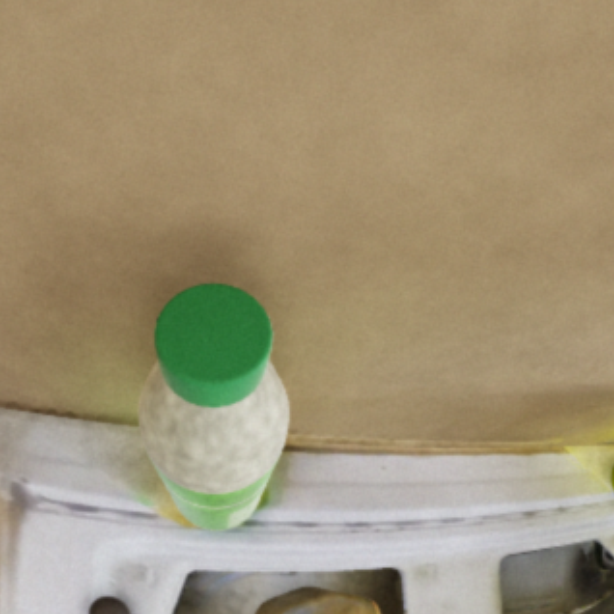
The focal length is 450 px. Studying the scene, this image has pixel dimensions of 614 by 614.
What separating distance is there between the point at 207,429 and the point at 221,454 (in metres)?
0.011

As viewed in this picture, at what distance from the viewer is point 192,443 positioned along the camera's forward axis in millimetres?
122

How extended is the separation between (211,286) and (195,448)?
4.8 cm

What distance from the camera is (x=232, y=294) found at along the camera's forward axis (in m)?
0.114

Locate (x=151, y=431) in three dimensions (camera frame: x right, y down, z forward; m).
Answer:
(-0.050, 0.038, 0.131)

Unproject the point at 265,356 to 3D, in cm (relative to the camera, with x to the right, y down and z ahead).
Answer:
(-1.0, 1.2, 10.7)

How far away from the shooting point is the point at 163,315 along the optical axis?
0.107 m

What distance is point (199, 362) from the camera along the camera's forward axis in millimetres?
102

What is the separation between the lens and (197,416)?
0.117 meters

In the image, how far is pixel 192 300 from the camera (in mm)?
111

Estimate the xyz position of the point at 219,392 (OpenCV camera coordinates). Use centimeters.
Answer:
(-2.1, 2.0, 10.3)

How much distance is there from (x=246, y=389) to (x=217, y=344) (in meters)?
0.013

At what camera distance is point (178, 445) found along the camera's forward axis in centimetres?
12.4

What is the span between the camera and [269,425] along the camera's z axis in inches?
5.23

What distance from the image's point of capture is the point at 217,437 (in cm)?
12.1
